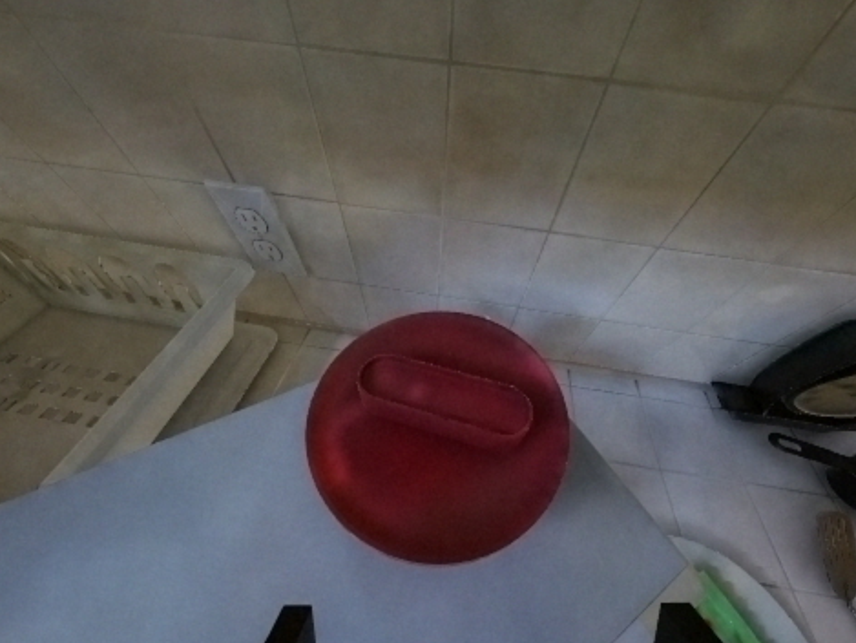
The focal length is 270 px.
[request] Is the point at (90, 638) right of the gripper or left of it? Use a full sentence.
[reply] Relative to my fingers, the point at (90, 638) is on my left.
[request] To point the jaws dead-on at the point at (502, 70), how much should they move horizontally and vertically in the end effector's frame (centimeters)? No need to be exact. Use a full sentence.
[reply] The alignment correction needed for the point at (502, 70) in the tool frame is 3cm to the right and 24cm up.
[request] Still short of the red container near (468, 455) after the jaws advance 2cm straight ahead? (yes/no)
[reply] yes
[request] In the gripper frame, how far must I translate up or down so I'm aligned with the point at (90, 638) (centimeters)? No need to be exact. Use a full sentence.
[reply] The TCP, moving up or down in the end effector's frame to center on the point at (90, 638), needs to go 6cm down.
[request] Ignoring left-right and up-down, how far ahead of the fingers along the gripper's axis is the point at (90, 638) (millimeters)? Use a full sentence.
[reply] Ignoring sideways offset, the point at (90, 638) is ahead of the fingertips along the approach axis by 27mm.
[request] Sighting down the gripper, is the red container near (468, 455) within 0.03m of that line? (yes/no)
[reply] yes
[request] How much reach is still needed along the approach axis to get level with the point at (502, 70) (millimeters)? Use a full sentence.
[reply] Only counting the approach direction, the point at (502, 70) is forward of the fingertip plane by 157mm.
